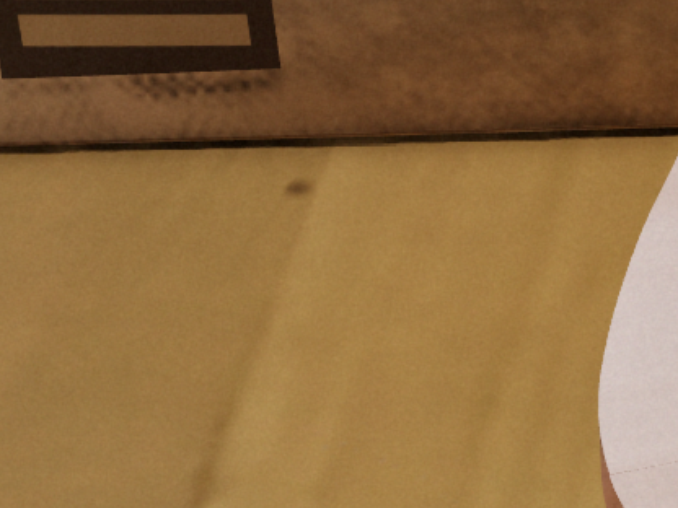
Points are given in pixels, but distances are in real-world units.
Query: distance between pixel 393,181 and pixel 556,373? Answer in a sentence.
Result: The straight-line distance between pixel 393,181 and pixel 556,373 is 5.6cm.
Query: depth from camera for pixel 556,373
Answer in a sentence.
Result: Pixel 556,373 lies at roughly 80.1cm from the camera.
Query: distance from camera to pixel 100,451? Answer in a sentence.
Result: From the look of it, pixel 100,451 is 79.6cm from the camera.
